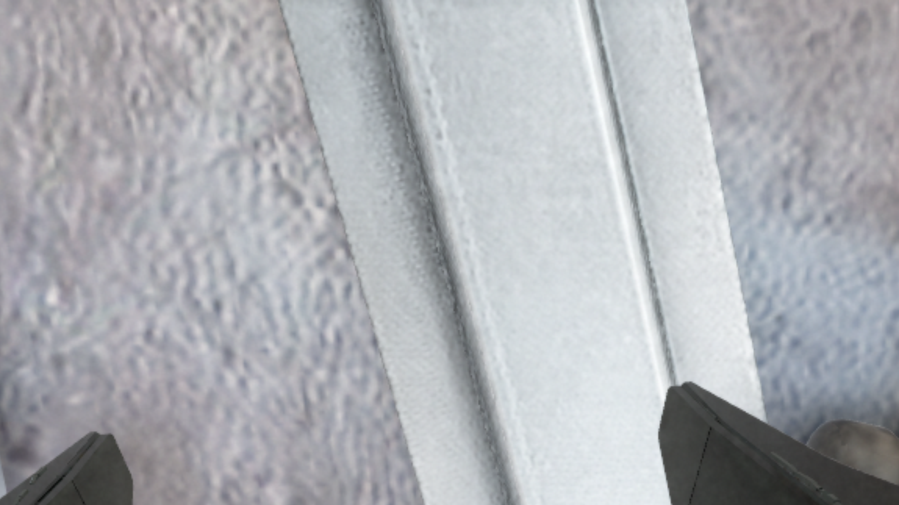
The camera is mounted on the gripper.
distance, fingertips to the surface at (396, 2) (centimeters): 14
